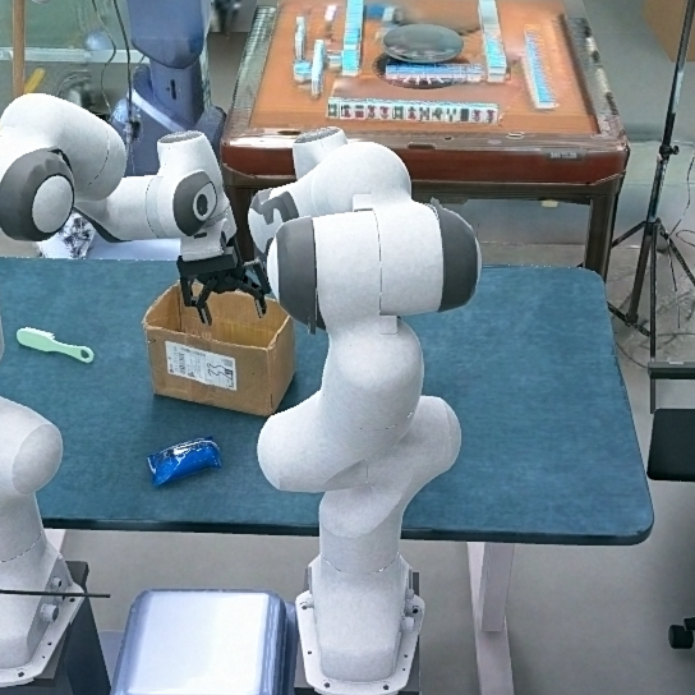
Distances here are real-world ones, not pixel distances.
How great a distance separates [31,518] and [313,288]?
2.078 feet

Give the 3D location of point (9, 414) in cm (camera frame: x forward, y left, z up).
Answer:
(136.0, 41.6, -8.3)

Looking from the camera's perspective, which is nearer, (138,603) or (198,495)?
(138,603)

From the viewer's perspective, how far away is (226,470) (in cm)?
183.5

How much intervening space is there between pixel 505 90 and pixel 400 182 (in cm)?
184.1

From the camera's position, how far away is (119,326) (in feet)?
6.996

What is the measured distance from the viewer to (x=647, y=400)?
3.061m

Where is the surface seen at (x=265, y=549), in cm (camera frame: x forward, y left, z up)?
(266.0, 19.9, -48.8)

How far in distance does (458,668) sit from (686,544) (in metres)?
0.674

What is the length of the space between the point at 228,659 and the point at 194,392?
1.846ft

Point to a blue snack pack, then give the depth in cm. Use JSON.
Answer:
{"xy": [168, 461], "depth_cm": 180.6}

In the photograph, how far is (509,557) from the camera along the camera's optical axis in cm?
227.7

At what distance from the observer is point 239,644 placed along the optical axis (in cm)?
153.8

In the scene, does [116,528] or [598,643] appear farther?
[598,643]

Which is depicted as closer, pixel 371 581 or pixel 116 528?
pixel 371 581

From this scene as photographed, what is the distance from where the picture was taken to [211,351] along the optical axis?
187.1 cm

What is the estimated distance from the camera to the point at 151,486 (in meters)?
1.810

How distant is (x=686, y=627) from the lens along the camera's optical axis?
239.2 cm
